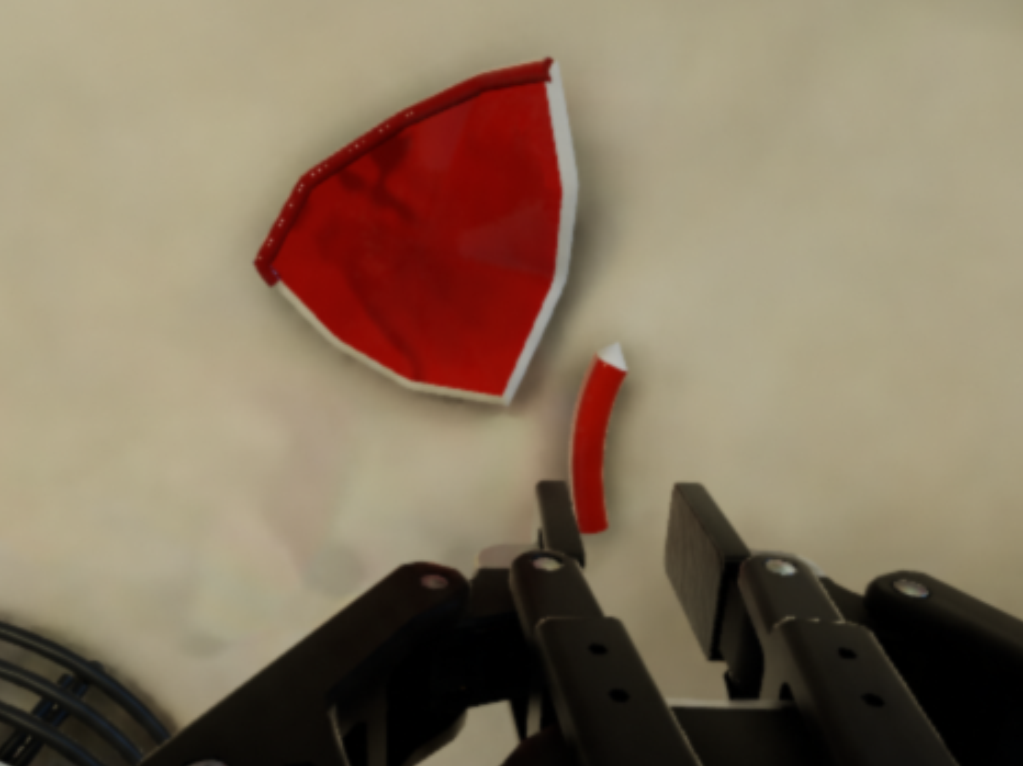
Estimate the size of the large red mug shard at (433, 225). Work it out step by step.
Real span ≈ 8.3 cm
Edges: (365, 364), (515, 63)
Span in the image = √((515 - 365)² + (364 - 63)²) = 336 px
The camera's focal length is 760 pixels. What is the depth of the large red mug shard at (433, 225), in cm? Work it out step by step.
Depth = focal length × real span / span in the image = 760 × 8.3 / 336 = 18.8 cm
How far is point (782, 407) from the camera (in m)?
0.220
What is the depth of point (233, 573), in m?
0.241
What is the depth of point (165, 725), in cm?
26.1
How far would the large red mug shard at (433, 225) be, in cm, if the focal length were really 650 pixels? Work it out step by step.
Depth = focal length × real span / span in the image = 650 × 8.3 / 336 = 16.1 cm
